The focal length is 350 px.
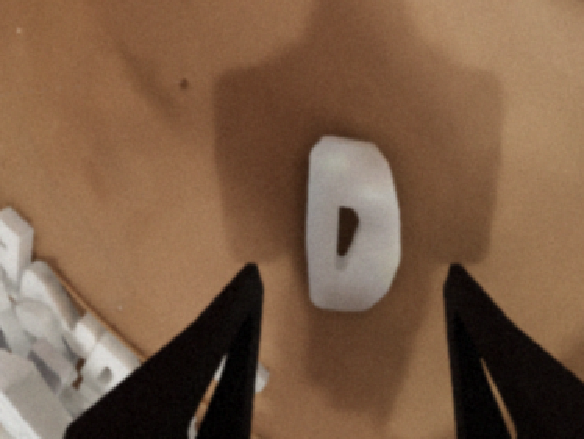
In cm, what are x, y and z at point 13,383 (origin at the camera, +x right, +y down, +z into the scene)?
(-14.9, 8.3, 12.8)

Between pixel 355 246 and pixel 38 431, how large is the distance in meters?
0.20

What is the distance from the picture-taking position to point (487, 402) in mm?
81

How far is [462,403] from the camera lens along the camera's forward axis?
83 millimetres

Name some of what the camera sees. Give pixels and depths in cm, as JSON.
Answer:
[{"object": "large white foam slab", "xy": [32, 408], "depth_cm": 13.5}]

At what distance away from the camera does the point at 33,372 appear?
0.14 meters

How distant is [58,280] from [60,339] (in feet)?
0.13

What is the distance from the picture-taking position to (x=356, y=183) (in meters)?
0.12

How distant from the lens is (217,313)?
8.5 cm

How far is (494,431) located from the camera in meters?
0.08

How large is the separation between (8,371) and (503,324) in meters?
0.23

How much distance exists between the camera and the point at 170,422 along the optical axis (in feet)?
0.18

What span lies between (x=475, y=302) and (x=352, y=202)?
0.06 m

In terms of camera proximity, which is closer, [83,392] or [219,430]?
[219,430]

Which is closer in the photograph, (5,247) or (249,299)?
(249,299)

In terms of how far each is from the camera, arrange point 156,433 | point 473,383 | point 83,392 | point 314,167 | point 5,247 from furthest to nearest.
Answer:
1. point 83,392
2. point 5,247
3. point 314,167
4. point 473,383
5. point 156,433

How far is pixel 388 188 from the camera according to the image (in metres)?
0.12

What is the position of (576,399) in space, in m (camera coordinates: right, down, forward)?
(0.050, 0.034, 0.043)
